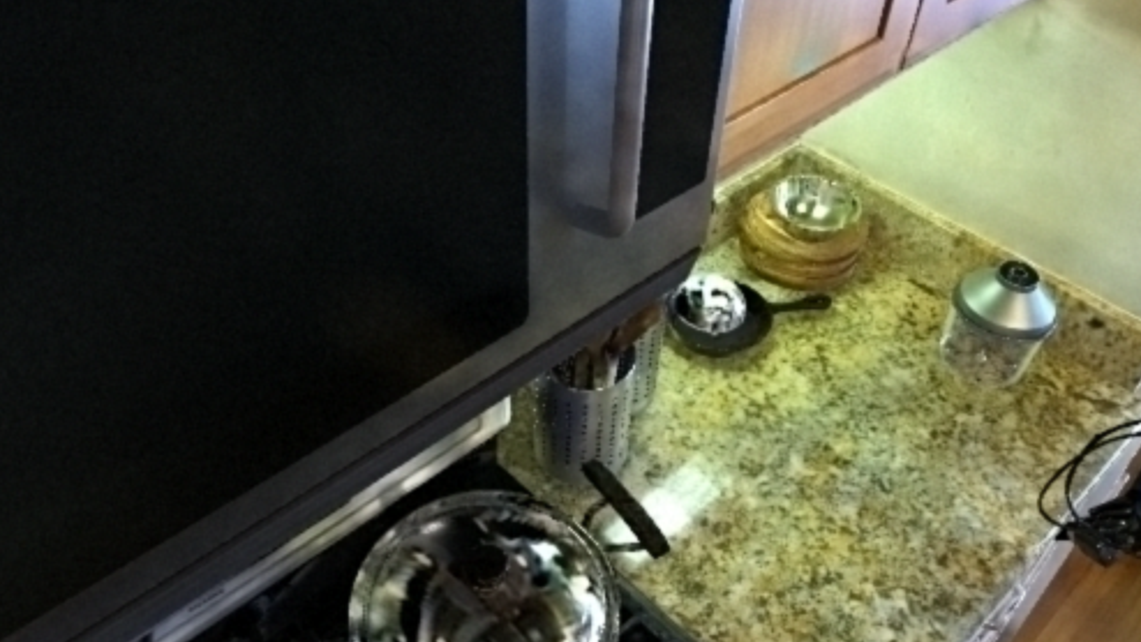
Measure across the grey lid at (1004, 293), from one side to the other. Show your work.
Physical size ≈ 11.0 cm
Edges: (1004, 260), (1004, 338)
Apparent size = 338 - 260 = 78 px
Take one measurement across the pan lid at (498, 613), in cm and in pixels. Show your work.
Physical size ≈ 27.1 cm
Edges: (349, 613), (618, 613)
Apparent size = 618 - 349 = 269 px
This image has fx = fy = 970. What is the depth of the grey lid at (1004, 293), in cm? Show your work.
Distance = focal length × physical size / apparent size = 970 × 11.0 / 78 = 136.8 cm
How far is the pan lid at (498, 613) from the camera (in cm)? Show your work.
Distance = focal length × physical size / apparent size = 970 × 27.1 / 269 = 97.7 cm
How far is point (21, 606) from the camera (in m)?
0.438
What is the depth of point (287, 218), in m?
0.431
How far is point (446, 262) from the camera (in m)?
0.525
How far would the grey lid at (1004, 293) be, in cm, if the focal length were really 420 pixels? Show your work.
Distance = focal length × physical size / apparent size = 420 × 11.0 / 78 = 59.2 cm
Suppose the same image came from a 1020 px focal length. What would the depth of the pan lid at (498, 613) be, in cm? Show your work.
Distance = focal length × physical size / apparent size = 1020 × 27.1 / 269 = 102.8 cm
